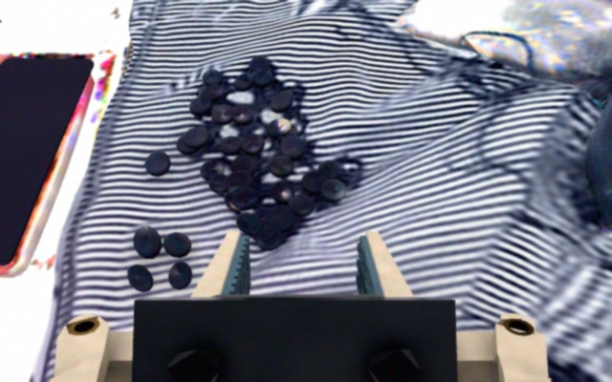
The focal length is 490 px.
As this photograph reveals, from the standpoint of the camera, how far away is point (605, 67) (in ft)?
0.88

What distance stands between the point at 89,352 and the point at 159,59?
277 millimetres

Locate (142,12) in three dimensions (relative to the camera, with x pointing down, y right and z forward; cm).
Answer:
(-13.2, -12.0, 35.9)

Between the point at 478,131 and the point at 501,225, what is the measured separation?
0.06m

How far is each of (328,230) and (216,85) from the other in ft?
0.40

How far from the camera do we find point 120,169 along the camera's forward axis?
0.956 feet

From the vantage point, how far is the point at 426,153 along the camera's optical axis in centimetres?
27.5

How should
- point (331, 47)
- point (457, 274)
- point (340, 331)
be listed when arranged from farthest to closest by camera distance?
point (331, 47), point (457, 274), point (340, 331)

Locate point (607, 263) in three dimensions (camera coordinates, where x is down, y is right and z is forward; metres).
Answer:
(0.037, 0.156, 0.252)

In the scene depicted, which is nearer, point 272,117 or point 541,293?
point 541,293

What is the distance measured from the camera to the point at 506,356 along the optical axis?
3.70 inches

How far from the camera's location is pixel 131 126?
12.09 inches

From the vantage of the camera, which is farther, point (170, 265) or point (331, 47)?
point (331, 47)

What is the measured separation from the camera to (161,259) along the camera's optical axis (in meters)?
0.26

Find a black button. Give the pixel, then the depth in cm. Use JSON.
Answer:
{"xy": [159, 168], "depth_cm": 28.1}

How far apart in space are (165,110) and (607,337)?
274mm

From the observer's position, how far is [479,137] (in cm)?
26.4

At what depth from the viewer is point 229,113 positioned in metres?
0.29
